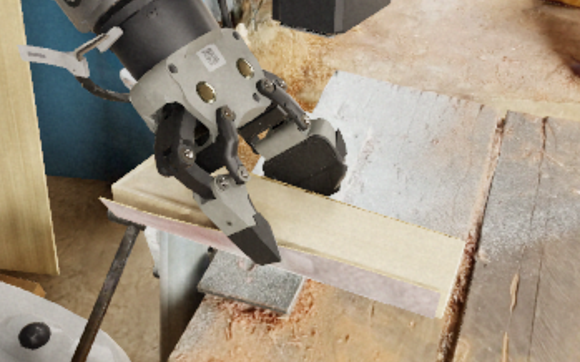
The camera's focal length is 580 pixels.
the depth at the bench vise located at [80, 357]? Roughly is fine. 0.8 m
Of the wooden block located at [341, 231] and the surface at [65, 161], which lies nearer to the camera? the wooden block located at [341, 231]
Need depth of the surface at [49, 75] from the camera. Roughly is fine. 1.5 m
